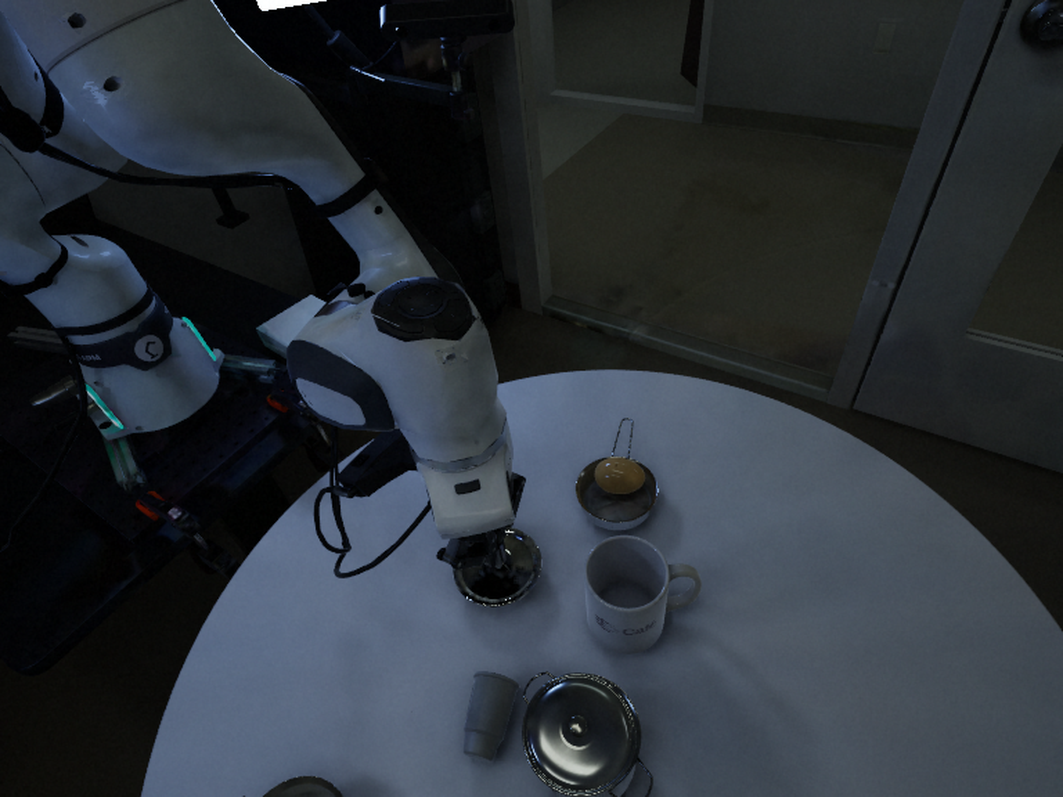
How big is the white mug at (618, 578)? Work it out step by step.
Real span ≈ 10.3 cm
Edge pixels: (590, 552), (664, 621)
Span in pixels = √((664 - 590)² + (621 - 552)²) = 101 px
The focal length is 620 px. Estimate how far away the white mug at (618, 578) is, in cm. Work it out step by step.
Depth = focal length · real span / span in pixels = 620 · 10.3 / 101 = 63.2 cm
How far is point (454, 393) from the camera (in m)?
0.457
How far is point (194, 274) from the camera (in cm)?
117.7
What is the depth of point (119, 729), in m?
1.356
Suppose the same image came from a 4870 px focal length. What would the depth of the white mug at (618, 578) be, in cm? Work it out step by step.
Depth = focal length · real span / span in pixels = 4870 · 10.3 / 101 = 496.6 cm
